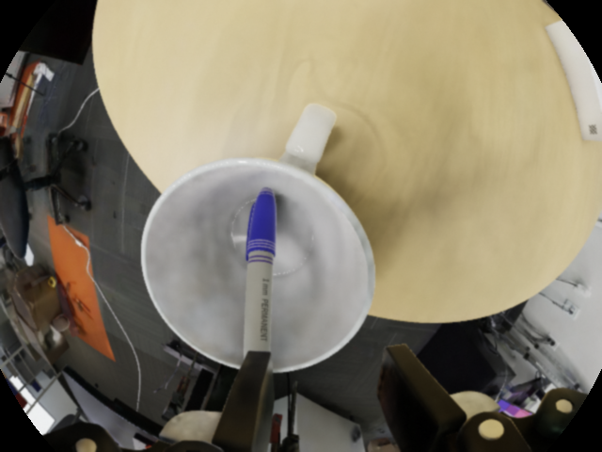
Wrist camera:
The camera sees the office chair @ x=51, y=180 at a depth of 0.733 m.
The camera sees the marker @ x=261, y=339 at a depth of 0.112 m.
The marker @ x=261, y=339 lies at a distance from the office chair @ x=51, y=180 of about 1.580 m.
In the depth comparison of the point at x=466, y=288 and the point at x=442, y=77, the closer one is the point at x=442, y=77.
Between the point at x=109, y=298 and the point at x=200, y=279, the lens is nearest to the point at x=200, y=279.
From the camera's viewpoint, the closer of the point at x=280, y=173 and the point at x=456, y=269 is the point at x=280, y=173.
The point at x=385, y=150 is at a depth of 0.166 m.
